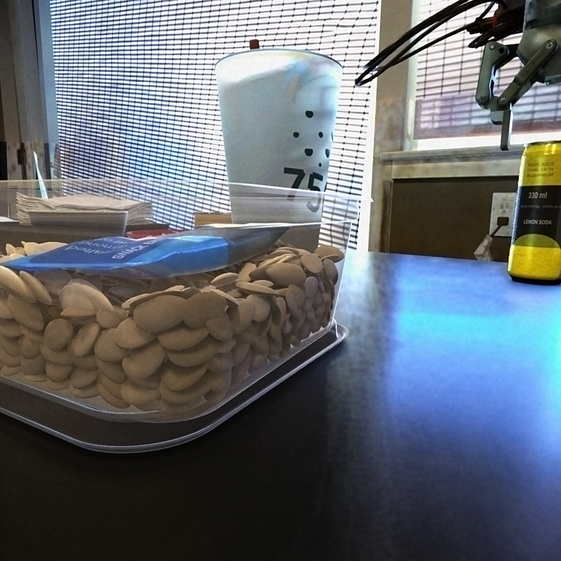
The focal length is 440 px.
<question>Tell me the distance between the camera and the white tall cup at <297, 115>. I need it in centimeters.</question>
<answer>As far as I can tell, the white tall cup at <297, 115> is 29.0 cm from the camera.</answer>
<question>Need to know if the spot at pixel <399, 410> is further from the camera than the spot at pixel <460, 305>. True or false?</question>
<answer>False</answer>
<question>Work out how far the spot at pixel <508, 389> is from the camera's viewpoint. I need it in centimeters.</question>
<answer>Along the camera's viewing axis, the spot at pixel <508, 389> is 18.1 cm out.</answer>
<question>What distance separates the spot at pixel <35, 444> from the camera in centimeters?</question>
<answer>The spot at pixel <35, 444> sits 13.4 cm from the camera.</answer>
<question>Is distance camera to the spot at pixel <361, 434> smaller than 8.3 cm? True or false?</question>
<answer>False</answer>
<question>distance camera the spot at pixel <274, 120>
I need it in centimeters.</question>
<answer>The camera's distance to the spot at pixel <274, 120> comes out to 28.9 cm.</answer>
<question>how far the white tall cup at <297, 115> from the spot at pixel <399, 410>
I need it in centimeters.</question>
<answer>A string stretched from the white tall cup at <297, 115> to the spot at pixel <399, 410> would measure 20.6 cm.</answer>
